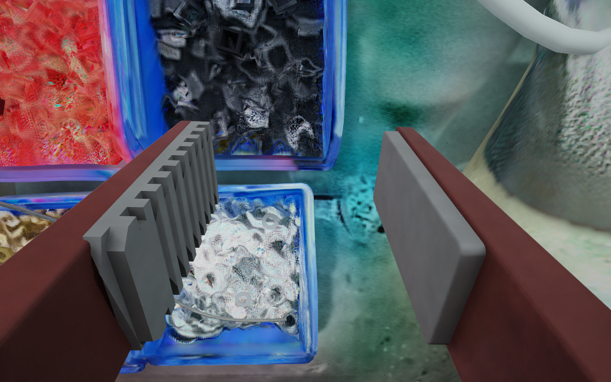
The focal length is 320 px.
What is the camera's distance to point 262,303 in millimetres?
243

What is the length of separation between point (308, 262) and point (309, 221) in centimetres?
2.6

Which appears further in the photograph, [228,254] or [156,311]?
[228,254]

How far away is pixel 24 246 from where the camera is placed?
3.4cm

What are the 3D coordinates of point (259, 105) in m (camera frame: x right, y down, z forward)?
(-0.029, -0.055, 0.205)

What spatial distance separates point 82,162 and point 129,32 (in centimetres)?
8.5

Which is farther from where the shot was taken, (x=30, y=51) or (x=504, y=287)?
(x=30, y=51)

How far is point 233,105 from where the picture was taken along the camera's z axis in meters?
0.205

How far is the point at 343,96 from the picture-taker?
6.91 inches

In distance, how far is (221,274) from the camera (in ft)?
0.783

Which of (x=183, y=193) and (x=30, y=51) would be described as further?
(x=30, y=51)

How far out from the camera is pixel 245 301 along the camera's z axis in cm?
24.3

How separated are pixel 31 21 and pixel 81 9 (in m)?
0.027

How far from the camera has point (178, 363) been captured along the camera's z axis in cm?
22.6

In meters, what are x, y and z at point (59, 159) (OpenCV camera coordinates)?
(-0.153, -0.019, 0.200)

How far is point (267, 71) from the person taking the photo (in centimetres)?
20.1

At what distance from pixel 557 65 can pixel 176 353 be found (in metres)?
0.285
